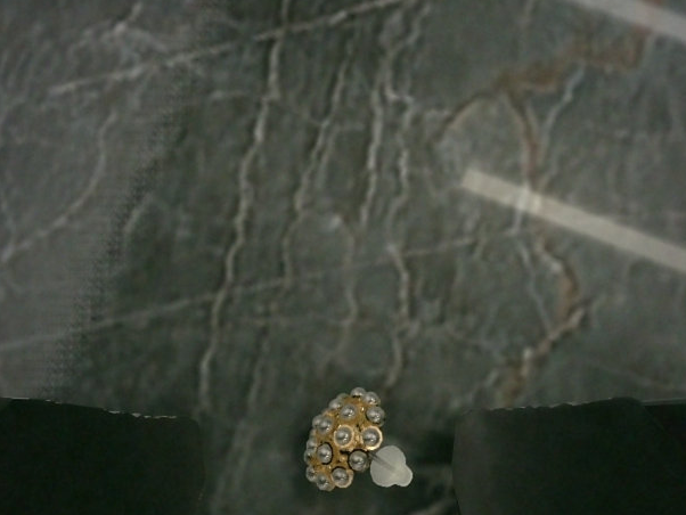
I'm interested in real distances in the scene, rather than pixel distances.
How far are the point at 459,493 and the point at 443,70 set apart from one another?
0.209ft

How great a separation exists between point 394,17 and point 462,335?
0.169ft

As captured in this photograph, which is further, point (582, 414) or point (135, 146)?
point (135, 146)

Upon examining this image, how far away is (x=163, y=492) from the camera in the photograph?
6.5 centimetres

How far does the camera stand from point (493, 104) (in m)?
0.091

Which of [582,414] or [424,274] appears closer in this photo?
[582,414]

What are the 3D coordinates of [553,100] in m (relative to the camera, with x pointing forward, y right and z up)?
(0.091, 0.033, 0.025)

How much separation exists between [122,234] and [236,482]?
1.67 inches

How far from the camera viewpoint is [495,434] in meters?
0.060

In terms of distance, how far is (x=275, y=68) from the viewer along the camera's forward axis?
0.298 feet

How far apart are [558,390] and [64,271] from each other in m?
0.079

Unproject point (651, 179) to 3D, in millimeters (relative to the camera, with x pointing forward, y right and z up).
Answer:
(90, 48, 12)

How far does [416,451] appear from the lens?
0.087 m

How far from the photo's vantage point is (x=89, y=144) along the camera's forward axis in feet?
0.295

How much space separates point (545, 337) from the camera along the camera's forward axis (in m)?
0.088

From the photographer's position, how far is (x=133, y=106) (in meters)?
0.090

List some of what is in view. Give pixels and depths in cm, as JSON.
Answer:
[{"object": "small pearl earring", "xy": [334, 450], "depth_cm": 7.6}]
